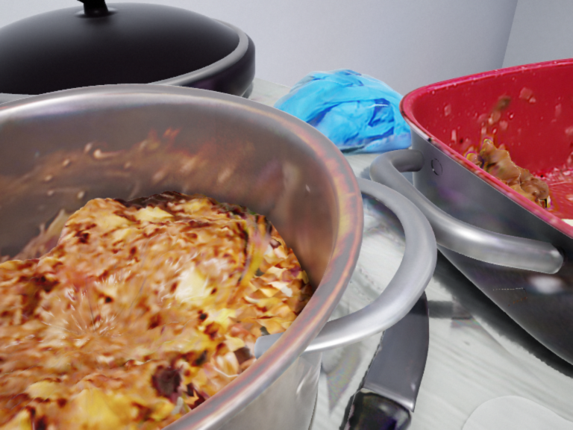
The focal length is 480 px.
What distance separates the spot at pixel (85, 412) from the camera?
I'd say 7.3 inches.

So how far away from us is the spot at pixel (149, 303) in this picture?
The spot at pixel (149, 303) sits about 9.2 inches away.

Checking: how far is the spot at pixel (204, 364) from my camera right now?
Its depth is about 8.0 inches.

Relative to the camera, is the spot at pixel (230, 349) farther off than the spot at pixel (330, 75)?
No

